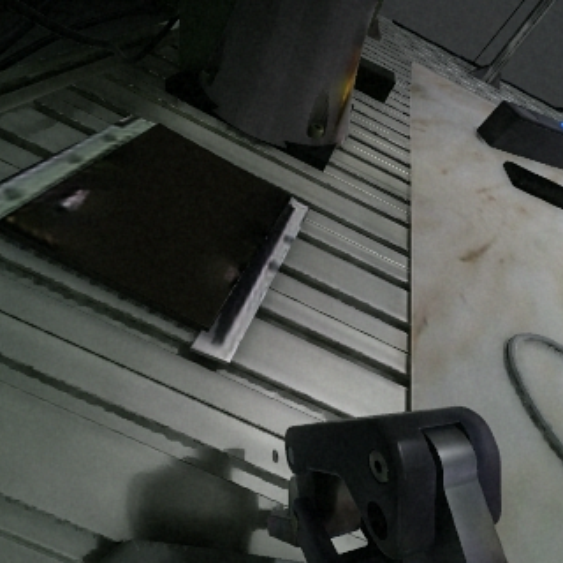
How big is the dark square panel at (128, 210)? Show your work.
True size ≈ 18.1 cm
Endpoints: (39, 161), (268, 288)
Size in the image = √((268 − 39)² + (288 − 161)²) = 262 px
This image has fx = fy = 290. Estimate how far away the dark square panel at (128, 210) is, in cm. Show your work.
Distance from the camera = focal length × true size / size in the image = 290 × 18.1 / 262 = 20.0 cm
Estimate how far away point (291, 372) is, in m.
0.183
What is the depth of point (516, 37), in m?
0.788
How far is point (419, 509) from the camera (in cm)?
5.2
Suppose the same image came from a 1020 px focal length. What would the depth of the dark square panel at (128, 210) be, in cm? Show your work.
Distance from the camera = focal length × true size / size in the image = 1020 × 18.1 / 262 = 70.5 cm
